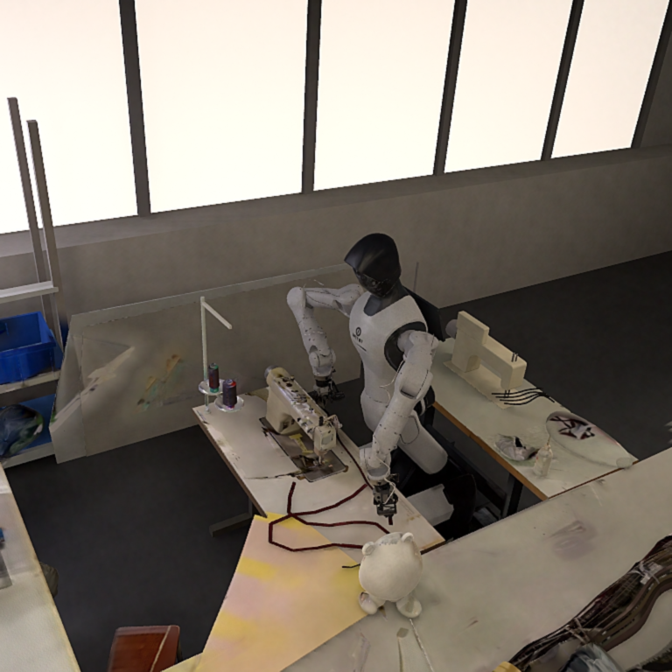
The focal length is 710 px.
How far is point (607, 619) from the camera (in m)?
2.317
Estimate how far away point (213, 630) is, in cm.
224.8
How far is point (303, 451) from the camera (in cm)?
303.7
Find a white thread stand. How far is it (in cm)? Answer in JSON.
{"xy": [206, 389], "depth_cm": 309.7}
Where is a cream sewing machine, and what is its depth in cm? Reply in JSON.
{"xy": [303, 444], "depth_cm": 307.8}
